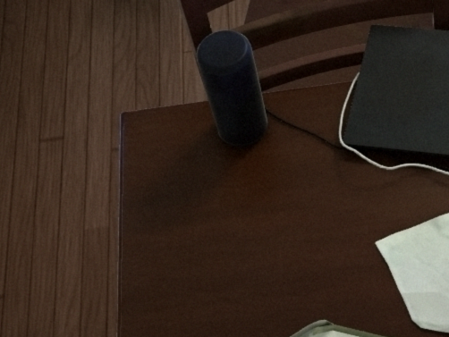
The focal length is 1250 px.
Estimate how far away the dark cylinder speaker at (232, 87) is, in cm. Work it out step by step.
Actual size ≈ 7.8 cm
Endpoints: (206, 95), (259, 80)
Size in the image = √((259 - 206)² + (95 - 80)²) = 55 px
Distance = focal length × actual size / size in the image = 1250 × 7.8 / 55 = 177.3 cm
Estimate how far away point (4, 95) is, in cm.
301.8
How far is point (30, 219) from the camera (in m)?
2.80
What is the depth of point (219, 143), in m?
1.88
